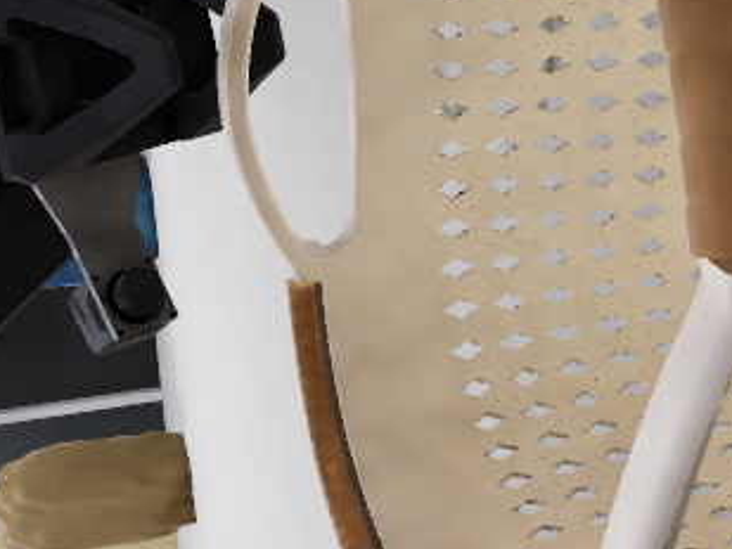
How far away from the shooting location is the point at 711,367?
139 millimetres

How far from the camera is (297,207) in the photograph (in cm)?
142.2

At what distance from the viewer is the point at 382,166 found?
425 millimetres

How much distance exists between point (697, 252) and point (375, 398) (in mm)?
293

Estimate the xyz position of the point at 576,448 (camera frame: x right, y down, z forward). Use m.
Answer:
(0.063, 0.053, 0.416)

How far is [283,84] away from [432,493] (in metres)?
1.042

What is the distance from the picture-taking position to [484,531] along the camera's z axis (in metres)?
0.389

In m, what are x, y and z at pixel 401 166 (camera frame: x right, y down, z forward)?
(0.011, -0.033, 0.426)

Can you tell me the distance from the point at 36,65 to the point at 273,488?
1.551 m

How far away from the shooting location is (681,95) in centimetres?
14.0

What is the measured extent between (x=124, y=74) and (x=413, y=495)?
0.622ft

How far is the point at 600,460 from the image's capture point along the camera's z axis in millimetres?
412

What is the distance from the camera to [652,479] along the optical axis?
14.2 centimetres

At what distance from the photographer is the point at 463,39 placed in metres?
0.415

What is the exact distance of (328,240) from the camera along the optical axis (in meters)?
1.269

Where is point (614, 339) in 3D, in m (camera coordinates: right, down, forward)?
(0.080, 0.021, 0.443)
